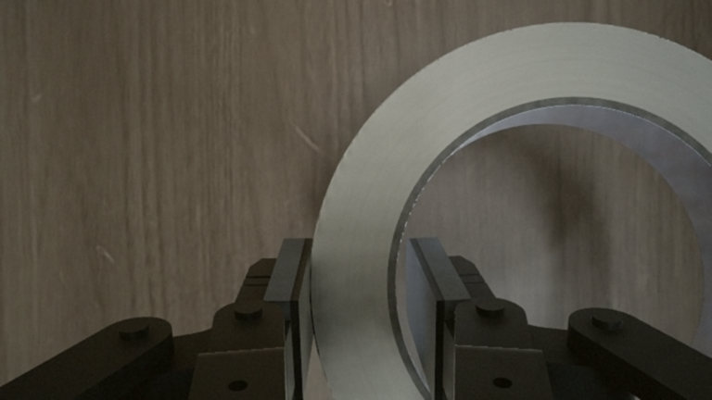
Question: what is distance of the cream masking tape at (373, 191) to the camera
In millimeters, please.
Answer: That's 144mm.

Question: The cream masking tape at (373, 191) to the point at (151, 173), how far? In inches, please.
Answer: 5.3in

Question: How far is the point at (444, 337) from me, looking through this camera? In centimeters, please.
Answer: Maybe 12.2cm.

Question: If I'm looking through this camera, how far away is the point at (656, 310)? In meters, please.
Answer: The depth is 0.247m.

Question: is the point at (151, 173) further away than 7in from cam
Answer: yes

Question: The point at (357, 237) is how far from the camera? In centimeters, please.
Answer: It's 14.3cm away.

